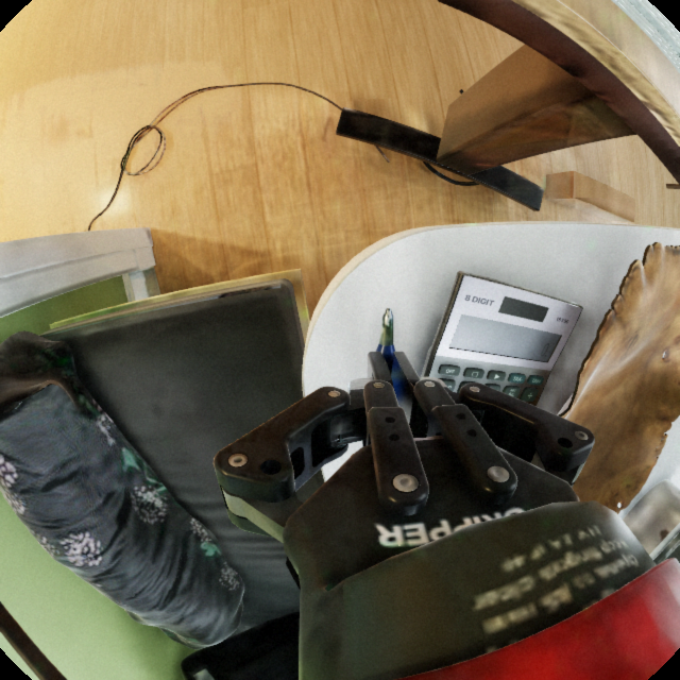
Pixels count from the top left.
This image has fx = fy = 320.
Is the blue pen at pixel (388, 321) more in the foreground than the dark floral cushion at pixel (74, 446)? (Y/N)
Y.

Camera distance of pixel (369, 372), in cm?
16.0 centimeters or so.

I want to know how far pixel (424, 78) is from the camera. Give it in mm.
That's 703 millimeters.

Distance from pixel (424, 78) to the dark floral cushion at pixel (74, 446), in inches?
47.3 inches

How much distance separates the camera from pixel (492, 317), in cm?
It's about 16.6 centimeters away.

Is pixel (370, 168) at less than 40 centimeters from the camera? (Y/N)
N.

